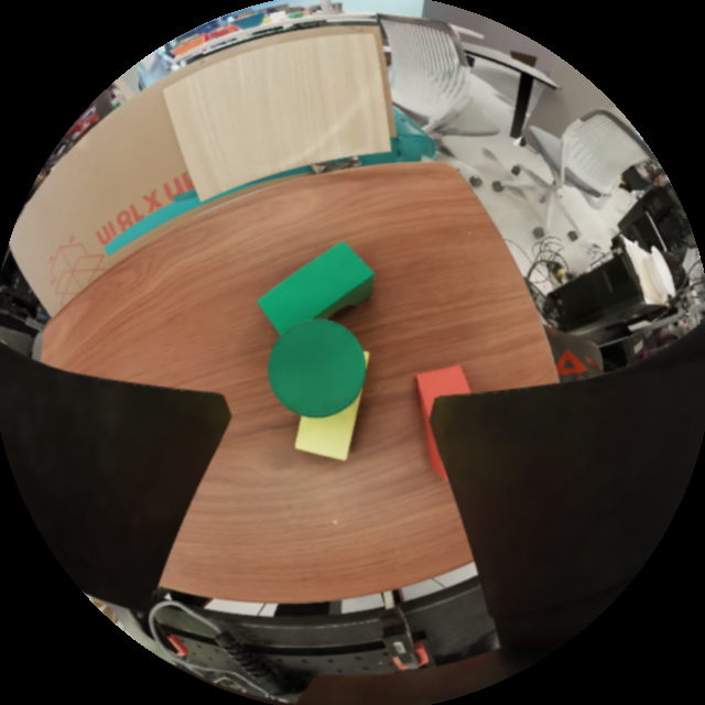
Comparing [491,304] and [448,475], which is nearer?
[448,475]

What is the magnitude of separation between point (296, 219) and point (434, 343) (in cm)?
13.6

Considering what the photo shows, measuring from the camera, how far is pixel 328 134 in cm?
18.4

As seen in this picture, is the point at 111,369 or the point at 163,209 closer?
the point at 111,369

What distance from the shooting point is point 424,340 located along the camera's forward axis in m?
0.151

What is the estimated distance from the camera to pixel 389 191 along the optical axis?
0.175m

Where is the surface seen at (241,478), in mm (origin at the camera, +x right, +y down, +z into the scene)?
(-71, 81, 135)

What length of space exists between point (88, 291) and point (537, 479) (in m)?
0.376

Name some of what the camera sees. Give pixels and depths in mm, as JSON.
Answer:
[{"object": "cardboard panel", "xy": [134, 179], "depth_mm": 150}, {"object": "black computer", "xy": [614, 284], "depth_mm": 523}, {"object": "teal strip", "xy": [142, 225], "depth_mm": 193}, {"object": "light grey chair", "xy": [554, 156], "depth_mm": 644}, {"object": "light wooden board", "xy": [267, 112], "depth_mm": 152}, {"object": "green cylinder", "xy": [328, 359], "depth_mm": 72}]

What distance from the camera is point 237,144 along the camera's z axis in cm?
17.0

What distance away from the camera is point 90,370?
0.148 m

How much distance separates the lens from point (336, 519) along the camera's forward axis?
5.14 inches

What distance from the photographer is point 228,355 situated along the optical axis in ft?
0.493

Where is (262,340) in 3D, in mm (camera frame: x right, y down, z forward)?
(-57, -7, 152)

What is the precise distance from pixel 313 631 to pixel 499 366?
0.880ft

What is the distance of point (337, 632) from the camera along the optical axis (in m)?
0.113

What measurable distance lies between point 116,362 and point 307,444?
0.191 meters

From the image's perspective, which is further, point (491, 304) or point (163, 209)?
point (163, 209)
